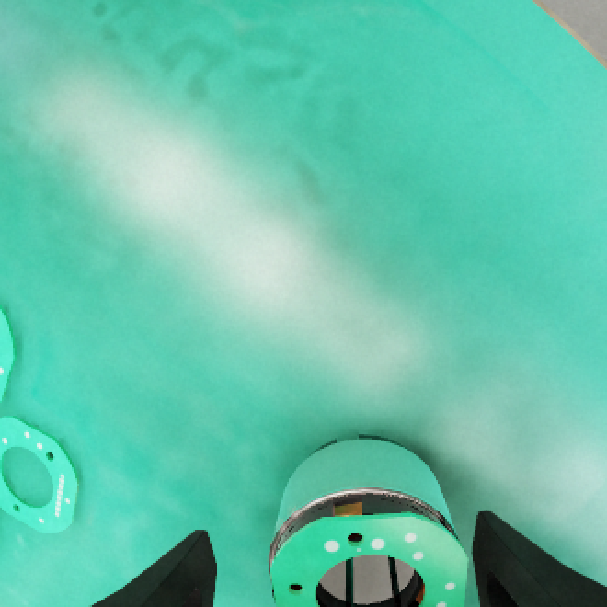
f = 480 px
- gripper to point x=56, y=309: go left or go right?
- left
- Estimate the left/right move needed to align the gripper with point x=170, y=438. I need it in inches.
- 2.0 inches to the left
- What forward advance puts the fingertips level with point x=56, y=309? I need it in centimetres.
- roughly 3.6 centimetres
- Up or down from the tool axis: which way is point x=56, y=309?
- up
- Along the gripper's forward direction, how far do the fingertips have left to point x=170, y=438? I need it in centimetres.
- roughly 2.8 centimetres
